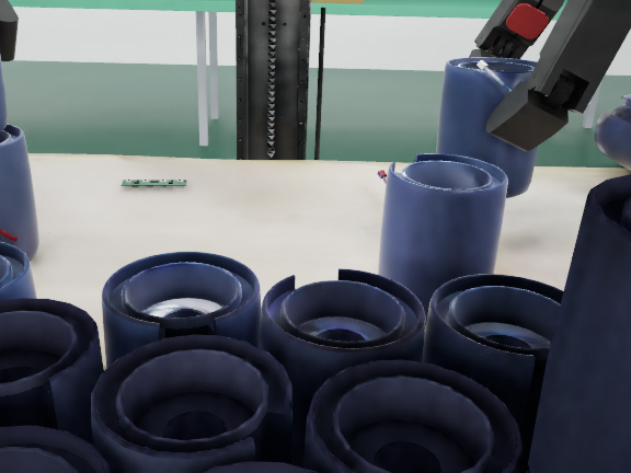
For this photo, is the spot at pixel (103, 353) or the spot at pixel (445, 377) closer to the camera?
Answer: the spot at pixel (445, 377)
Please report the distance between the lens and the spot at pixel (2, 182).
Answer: 21.4 inches
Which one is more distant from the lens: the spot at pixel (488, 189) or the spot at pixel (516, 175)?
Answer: the spot at pixel (516, 175)
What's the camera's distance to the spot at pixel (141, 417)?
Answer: 12.5 inches
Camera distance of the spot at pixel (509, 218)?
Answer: 29.0 inches
